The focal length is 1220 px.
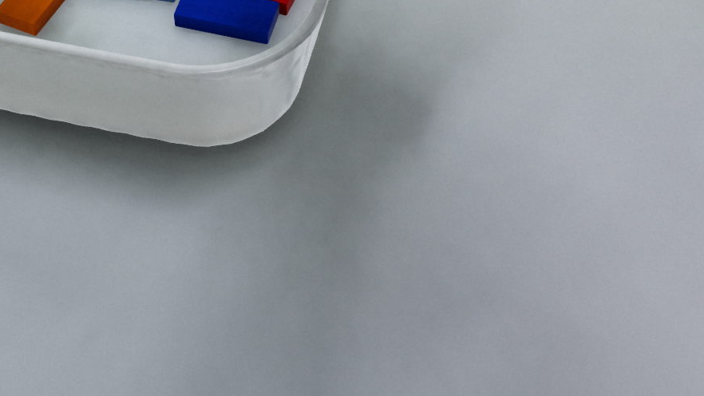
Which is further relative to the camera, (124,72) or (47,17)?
(47,17)

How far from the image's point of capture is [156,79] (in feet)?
1.48

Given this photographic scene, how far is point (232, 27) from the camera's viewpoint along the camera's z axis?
0.53 meters

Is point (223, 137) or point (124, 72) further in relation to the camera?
point (223, 137)

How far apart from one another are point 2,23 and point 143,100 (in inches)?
4.04

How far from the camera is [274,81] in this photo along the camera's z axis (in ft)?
1.54

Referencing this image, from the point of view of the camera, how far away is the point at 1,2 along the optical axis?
528 mm

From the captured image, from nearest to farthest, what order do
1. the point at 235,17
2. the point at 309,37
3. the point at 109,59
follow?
1. the point at 109,59
2. the point at 309,37
3. the point at 235,17

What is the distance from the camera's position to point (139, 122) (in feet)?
1.58

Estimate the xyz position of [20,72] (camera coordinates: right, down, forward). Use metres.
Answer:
(-0.128, -0.048, 0.469)

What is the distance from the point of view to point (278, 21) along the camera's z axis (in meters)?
0.54

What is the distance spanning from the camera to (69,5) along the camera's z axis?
1.771 ft

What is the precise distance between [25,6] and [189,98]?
11.4cm

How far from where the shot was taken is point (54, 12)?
53.5 cm

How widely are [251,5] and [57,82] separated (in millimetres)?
102

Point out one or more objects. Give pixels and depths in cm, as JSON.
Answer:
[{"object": "dark blue domino", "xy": [218, 17], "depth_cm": 52.8}]

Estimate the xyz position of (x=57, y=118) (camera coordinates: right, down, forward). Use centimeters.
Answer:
(-12.0, -3.2, 49.5)
